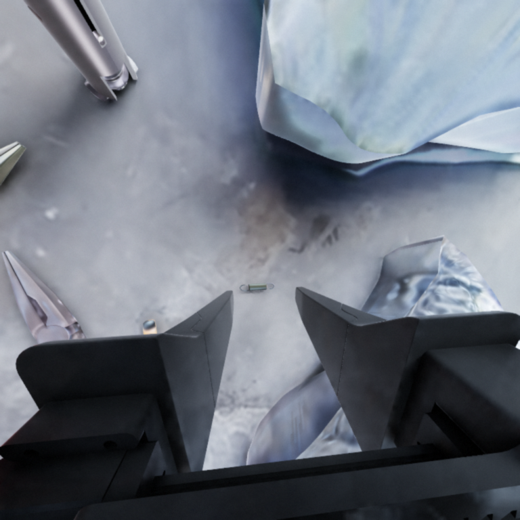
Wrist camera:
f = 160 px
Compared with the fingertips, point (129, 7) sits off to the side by 0.08 metres left.
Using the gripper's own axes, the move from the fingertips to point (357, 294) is 0.10 metres right, 0.02 metres down and 0.04 metres forward.
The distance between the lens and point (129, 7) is 0.11 metres.
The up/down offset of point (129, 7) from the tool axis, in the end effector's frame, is 0.18 metres up.
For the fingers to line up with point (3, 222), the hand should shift 0.16 metres left.
